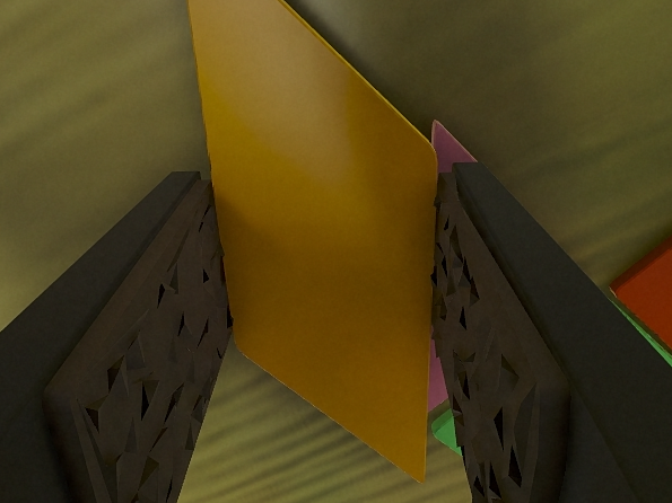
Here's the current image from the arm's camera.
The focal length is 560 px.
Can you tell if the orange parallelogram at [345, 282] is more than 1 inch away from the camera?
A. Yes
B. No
A
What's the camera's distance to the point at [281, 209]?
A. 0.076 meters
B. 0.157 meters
A
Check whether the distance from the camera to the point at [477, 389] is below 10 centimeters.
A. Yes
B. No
A
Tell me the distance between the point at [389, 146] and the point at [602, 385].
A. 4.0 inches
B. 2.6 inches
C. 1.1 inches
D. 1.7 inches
D
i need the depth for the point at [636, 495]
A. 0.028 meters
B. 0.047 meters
A
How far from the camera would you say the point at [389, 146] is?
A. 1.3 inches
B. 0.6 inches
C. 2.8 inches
C
